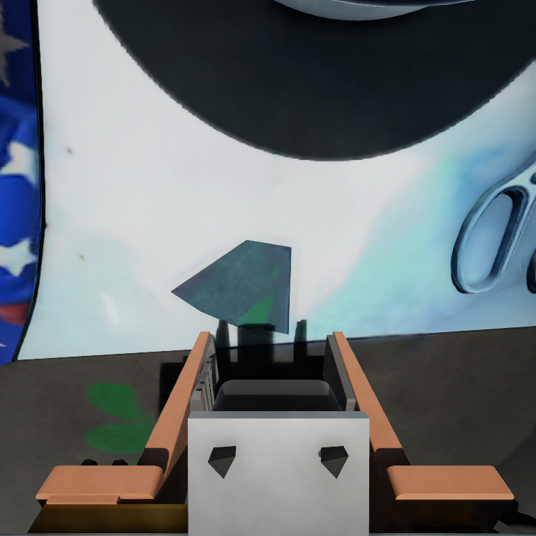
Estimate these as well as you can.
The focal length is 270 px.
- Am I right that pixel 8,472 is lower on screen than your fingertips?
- Yes.
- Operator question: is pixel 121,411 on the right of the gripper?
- no
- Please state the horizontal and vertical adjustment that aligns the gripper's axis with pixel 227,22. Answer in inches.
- It's 0.9 inches left and 5.8 inches up in the gripper's frame.
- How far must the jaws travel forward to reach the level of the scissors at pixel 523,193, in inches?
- Around 2.8 inches to go.
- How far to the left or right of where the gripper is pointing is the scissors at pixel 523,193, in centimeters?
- Should be 15.6 centimeters right.
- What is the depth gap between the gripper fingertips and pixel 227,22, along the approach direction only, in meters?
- It's 0.080 meters.
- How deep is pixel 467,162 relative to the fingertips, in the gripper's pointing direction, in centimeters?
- That'd be 8.0 centimeters.
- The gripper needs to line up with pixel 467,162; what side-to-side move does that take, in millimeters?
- Roughly 122 millimeters right.
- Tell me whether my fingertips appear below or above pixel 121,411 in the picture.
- The fingertips appear above pixel 121,411 in the picture.
